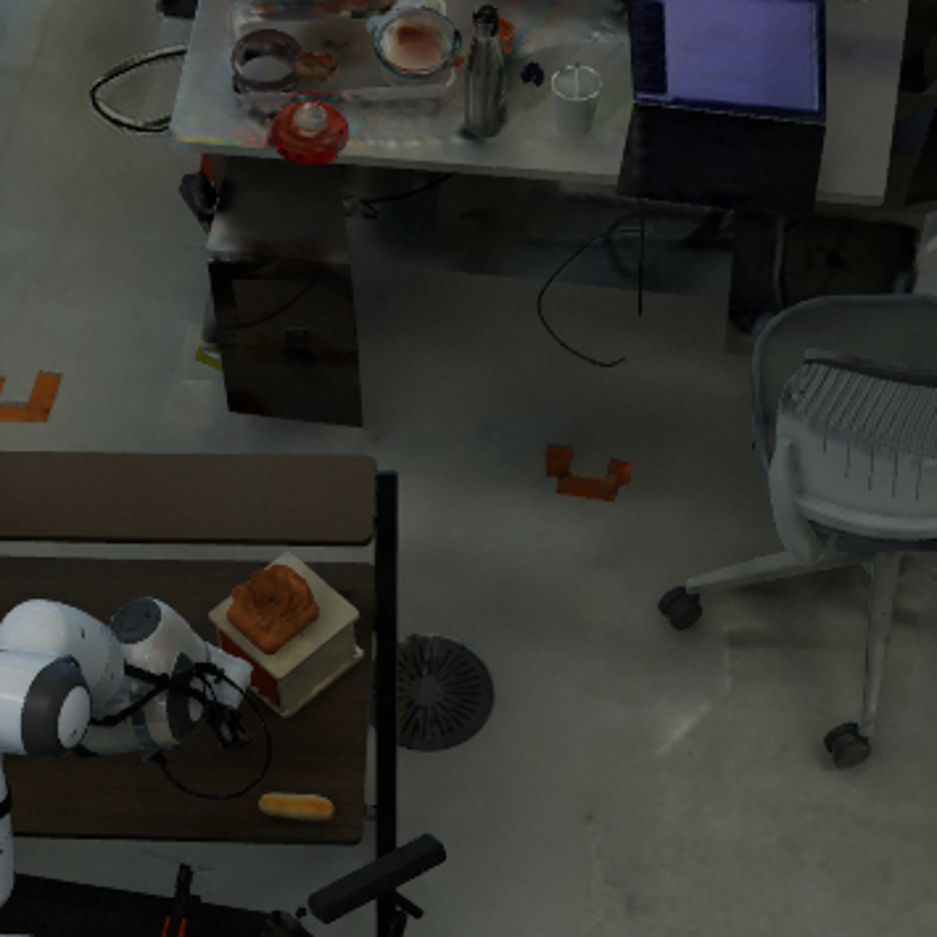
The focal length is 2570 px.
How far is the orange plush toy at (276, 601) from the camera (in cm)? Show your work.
True size ~ 11.5 cm
Edges: (240, 632), (306, 578)
Size in the image = sqrt((306 - 240)**2 + (632 - 578)**2) = 85 px
Depth = focal length * true size / size in the image = 2570 * 11.5 / 85 = 347.7 cm
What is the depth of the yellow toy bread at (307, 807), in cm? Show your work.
True size ~ 10.2 cm
Edges: (259, 804), (334, 809)
Size in the image = sqrt((334 - 259)**2 + (809 - 804)**2) = 75 px
Depth = focal length * true size / size in the image = 2570 * 10.2 / 75 = 349.5 cm
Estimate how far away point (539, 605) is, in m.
4.447
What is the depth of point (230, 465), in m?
3.643
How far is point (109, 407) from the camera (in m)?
4.765
